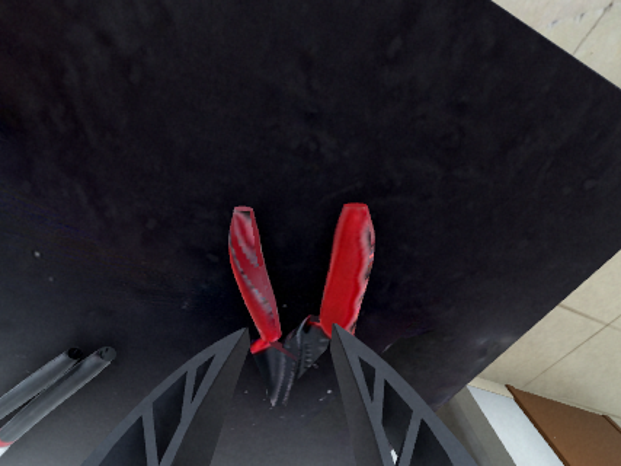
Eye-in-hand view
(1) Which one is closer to the lens, the red handled wire stripper located at [242, 238] or the surface at [163, 414], in this image?
Solution: The surface at [163, 414]
(2) Which one is closer to the lens, the surface at [447, 465] or the surface at [448, 423], in this image?
Solution: The surface at [447, 465]
(3) Estimate the true distance between the red handled wire stripper located at [242, 238] and the surface at [163, 414].
Solution: 6.3 cm
(4) What is the true 3D distance from the surface at [384, 423] to the surface at [207, 460]?
Solution: 5.6 cm
(5) The surface at [448, 423] is how far from the surface at [141, 457]?
Solution: 39.7 cm
(6) Tell me how far into the scene the surface at [384, 423] sits, measured from the camera.
Solution: 7.8 cm
(7) Range to the surface at [207, 460]?
Solution: 6.8 cm
